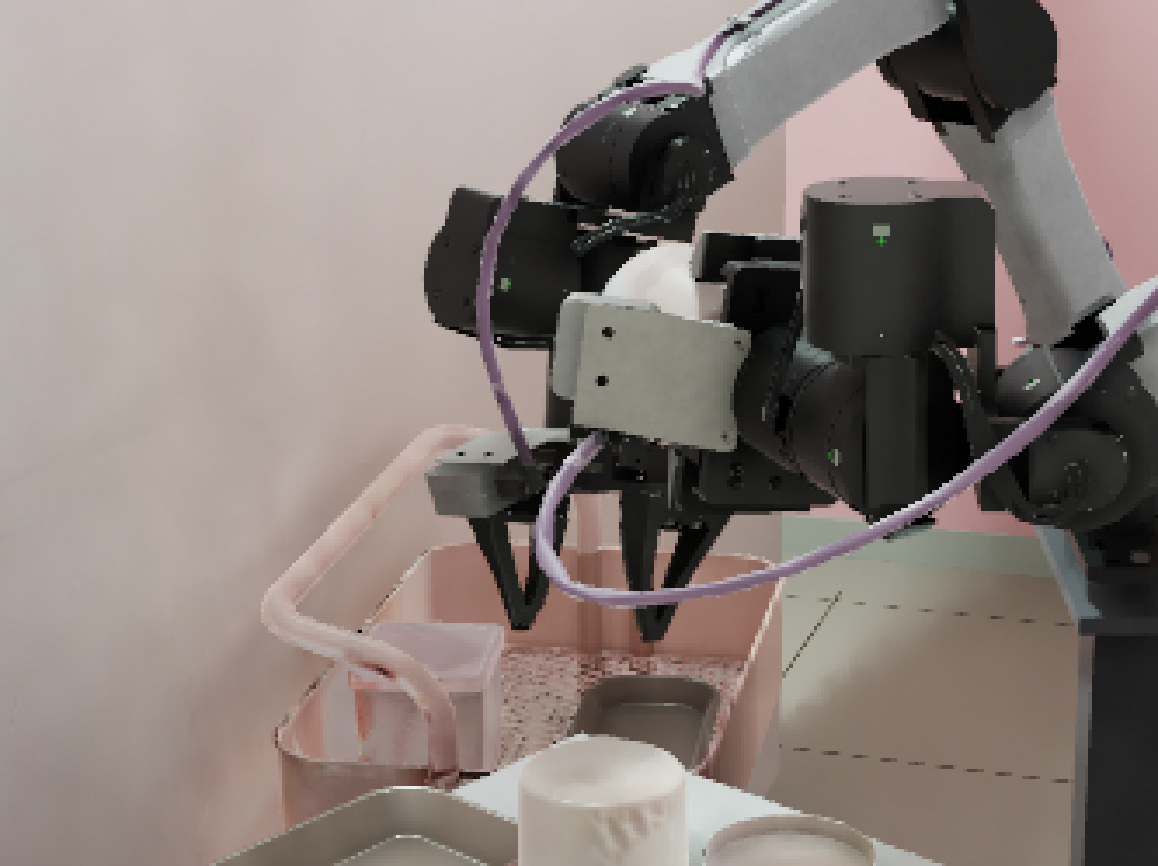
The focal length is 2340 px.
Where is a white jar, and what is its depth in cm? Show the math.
Location: (596, 836)
Opposite edges: (519, 852), (687, 852)
Size in pixels = 687 − 519 = 168 px
Real size ≈ 8.0 cm
Depth = focal length × real size / size in pixels = 2340 × 8.0 / 168 = 111.4 cm
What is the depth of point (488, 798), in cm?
127.6
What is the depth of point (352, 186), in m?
1.752
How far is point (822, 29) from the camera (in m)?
1.276
